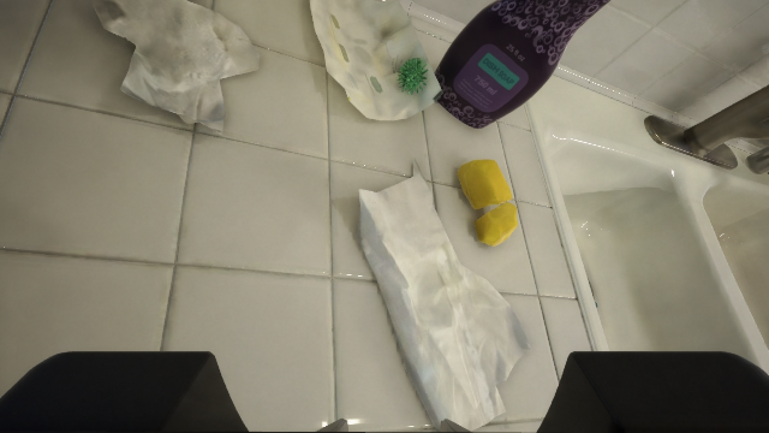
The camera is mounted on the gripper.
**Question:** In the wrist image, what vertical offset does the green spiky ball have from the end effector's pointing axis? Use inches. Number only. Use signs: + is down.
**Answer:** -3.0

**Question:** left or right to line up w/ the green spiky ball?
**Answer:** right

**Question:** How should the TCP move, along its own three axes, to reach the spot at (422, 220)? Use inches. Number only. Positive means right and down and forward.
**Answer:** 1.1, 1.7, 10.4

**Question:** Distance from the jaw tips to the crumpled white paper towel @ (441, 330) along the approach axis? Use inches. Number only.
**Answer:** 7.2

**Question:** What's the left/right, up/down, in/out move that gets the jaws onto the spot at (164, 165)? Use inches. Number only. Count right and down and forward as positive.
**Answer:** -6.6, -1.2, 7.7

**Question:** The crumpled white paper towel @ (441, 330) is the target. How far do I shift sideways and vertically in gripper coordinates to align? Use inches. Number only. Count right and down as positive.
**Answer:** 1.6, 4.0

